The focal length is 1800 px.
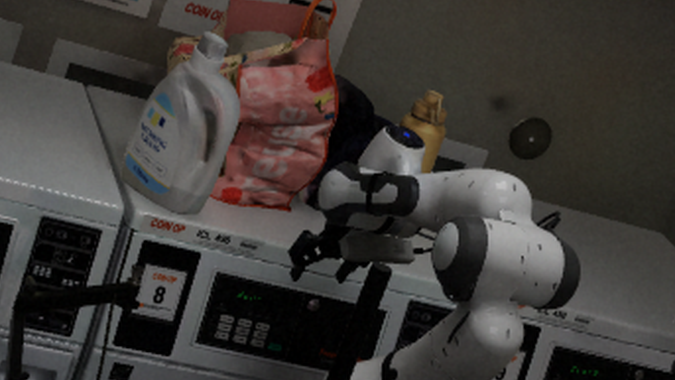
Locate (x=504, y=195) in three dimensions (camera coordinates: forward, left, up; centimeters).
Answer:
(254.6, -23.6, -0.8)

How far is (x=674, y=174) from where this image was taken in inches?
168.21

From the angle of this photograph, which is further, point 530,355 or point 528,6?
point 528,6

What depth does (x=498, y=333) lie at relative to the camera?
8.137 ft

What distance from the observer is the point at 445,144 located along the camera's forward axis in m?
4.09

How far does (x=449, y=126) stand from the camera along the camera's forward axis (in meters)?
4.08

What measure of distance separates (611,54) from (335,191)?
4.844 feet

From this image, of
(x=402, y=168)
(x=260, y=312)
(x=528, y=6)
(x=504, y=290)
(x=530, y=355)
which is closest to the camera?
(x=504, y=290)

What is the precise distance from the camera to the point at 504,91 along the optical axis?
4.08m

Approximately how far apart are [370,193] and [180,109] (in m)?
0.53

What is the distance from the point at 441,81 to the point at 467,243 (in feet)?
5.28

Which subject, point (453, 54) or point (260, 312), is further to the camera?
point (453, 54)

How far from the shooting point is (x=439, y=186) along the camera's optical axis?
2648 millimetres

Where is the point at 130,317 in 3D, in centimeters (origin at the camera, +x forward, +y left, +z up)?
(314.5, 35.8, -22.2)

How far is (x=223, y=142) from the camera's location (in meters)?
3.12

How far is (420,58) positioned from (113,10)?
690 millimetres

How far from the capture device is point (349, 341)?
7.354ft
